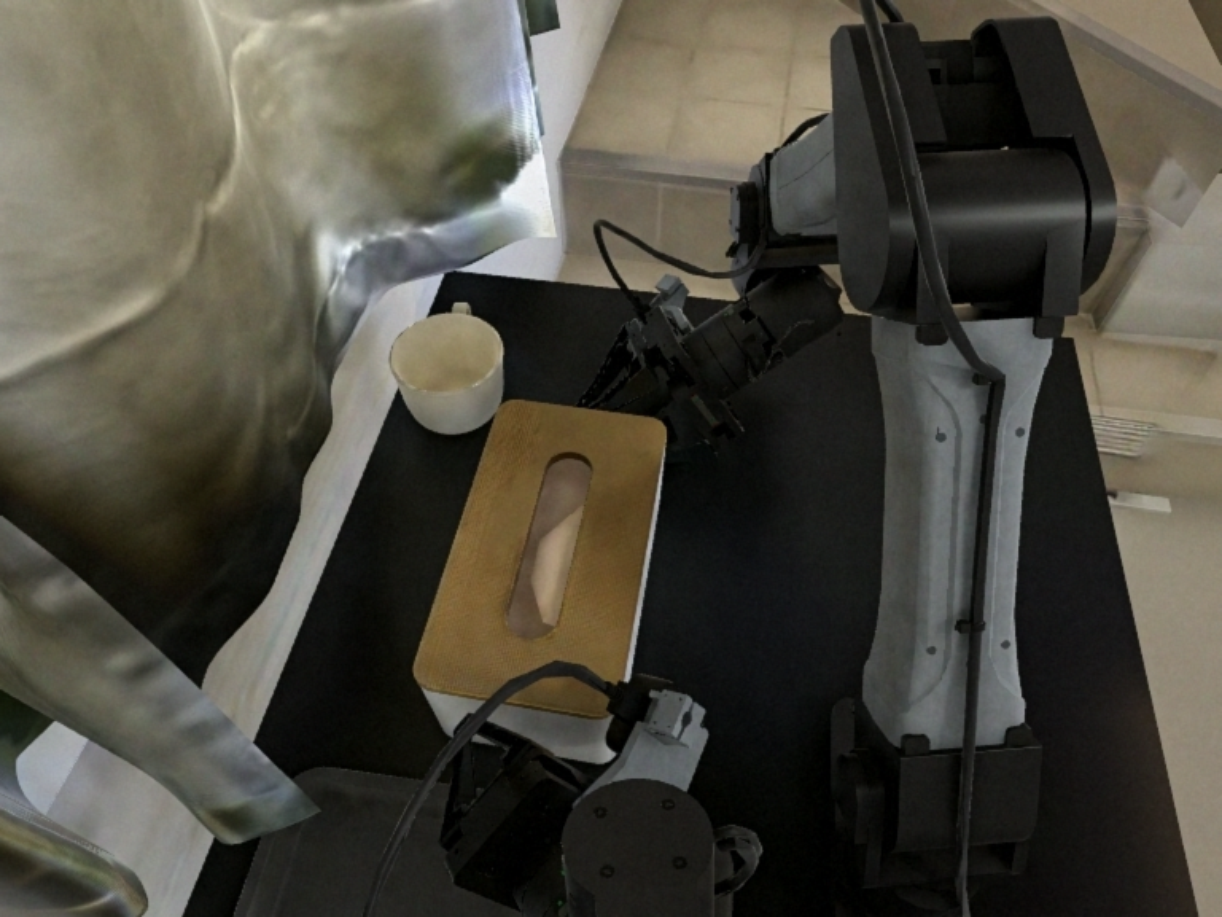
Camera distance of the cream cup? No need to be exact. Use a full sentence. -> The estimated depth of the cream cup from the camera is 76 cm.
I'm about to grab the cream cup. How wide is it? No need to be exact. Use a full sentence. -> The real width of the cream cup is roughly 9 cm.
